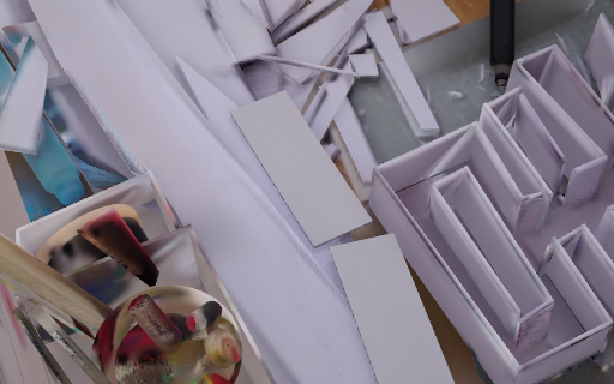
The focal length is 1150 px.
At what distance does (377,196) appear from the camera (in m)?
0.90

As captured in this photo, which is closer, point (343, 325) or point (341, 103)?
point (343, 325)

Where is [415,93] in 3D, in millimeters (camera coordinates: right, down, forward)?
(93, -85, 980)

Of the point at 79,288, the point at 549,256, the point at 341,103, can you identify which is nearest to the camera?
the point at 79,288

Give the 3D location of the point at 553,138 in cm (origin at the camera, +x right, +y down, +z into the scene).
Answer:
(20.0, -4.3, 92.7)

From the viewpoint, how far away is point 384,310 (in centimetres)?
83.0

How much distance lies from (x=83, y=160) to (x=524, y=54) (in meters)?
0.39

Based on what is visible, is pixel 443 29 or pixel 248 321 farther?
pixel 443 29

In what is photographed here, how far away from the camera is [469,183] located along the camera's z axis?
877mm

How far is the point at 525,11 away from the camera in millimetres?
1031

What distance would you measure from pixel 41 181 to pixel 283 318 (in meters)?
0.24

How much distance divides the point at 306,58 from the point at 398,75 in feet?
0.27

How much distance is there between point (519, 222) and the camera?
887 mm

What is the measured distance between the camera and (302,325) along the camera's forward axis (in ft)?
2.72

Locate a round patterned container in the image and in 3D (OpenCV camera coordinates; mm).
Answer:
(137, 327), at (-117, 93, 789)

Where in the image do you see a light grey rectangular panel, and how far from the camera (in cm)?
(405, 337), 81.7 cm

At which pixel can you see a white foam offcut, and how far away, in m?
[337,83], 0.984 m

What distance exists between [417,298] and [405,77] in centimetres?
23.3

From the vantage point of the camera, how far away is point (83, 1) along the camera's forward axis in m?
1.01

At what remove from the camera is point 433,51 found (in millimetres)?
1009
